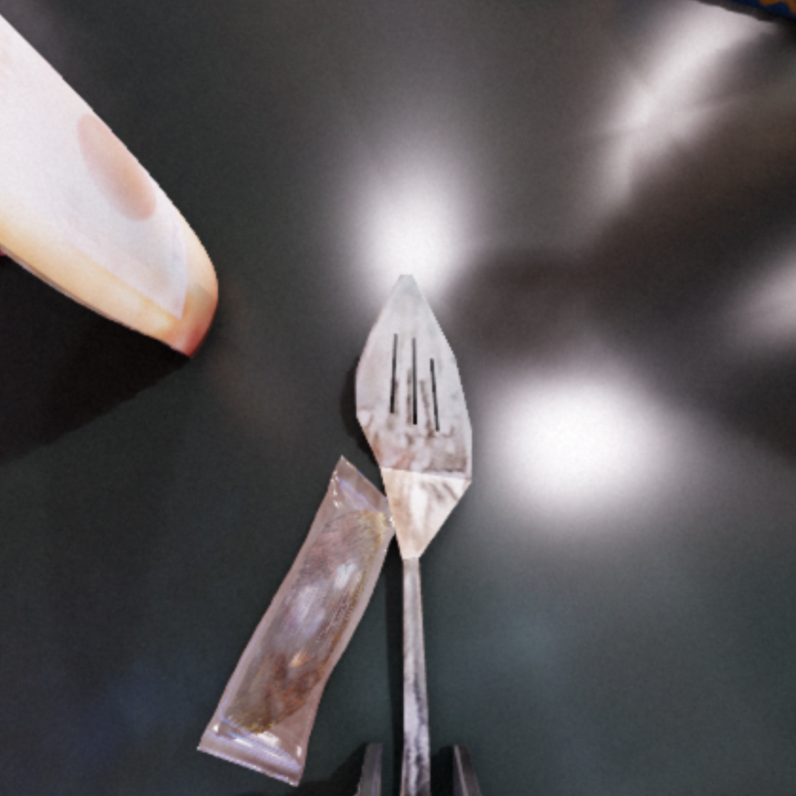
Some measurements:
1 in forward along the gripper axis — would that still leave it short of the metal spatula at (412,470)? no
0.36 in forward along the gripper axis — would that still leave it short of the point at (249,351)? yes
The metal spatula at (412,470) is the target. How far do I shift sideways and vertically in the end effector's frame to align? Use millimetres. Move the gripper 2 mm left and 126 mm up.
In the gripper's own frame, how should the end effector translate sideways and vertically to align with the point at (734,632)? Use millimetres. To center the point at (734,632) on the tool axis, the gripper moves 145 mm right and 52 mm up.
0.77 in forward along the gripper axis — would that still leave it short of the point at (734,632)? no
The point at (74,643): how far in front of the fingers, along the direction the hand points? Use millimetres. Something like 8 mm.
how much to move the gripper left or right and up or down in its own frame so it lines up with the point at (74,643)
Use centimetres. The sideways and vertical offset from the gripper's axis to the point at (74,643) is 15.5 cm left and 4.7 cm up.
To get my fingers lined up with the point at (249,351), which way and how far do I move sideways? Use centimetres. 9.0 cm left, more or less.
